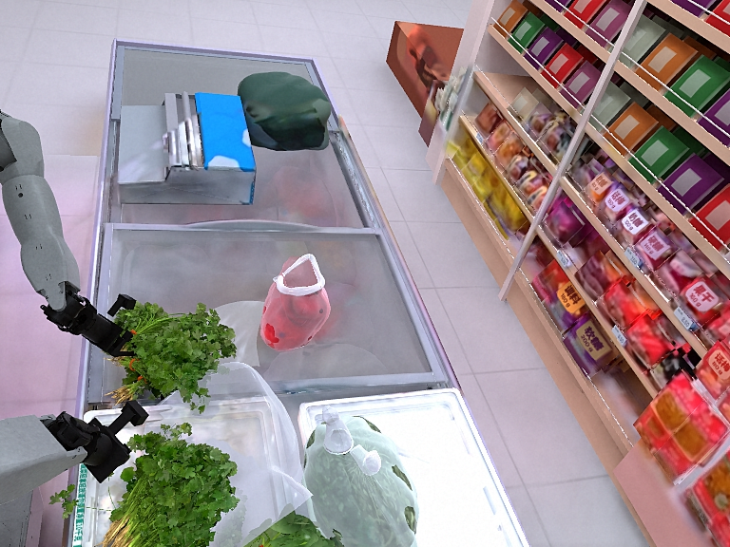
Input: What's the actual width of the box seen at (166, 162)?
Output: Around 0.46 metres across.
Input: depth from camera for the box seen at (166, 162)
Output: It's roughly 2.12 metres from the lens.
